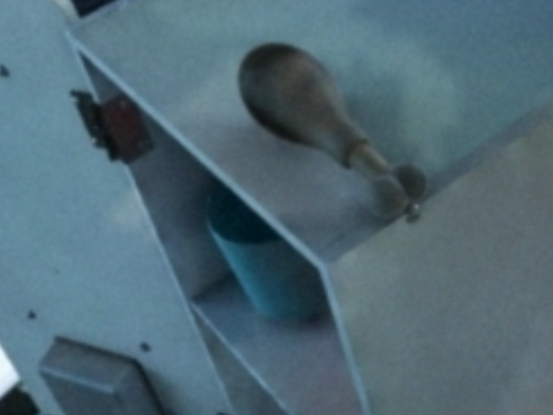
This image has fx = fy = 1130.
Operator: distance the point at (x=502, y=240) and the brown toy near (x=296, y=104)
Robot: 0.109 m
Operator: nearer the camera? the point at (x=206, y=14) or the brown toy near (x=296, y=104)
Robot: the brown toy near (x=296, y=104)
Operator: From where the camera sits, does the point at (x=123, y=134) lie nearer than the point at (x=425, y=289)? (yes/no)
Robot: no
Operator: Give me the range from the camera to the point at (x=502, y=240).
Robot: 0.494 m
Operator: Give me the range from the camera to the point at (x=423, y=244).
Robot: 0.466 m
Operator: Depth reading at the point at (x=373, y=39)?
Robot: 0.542 m
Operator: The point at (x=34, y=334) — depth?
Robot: 0.937 m
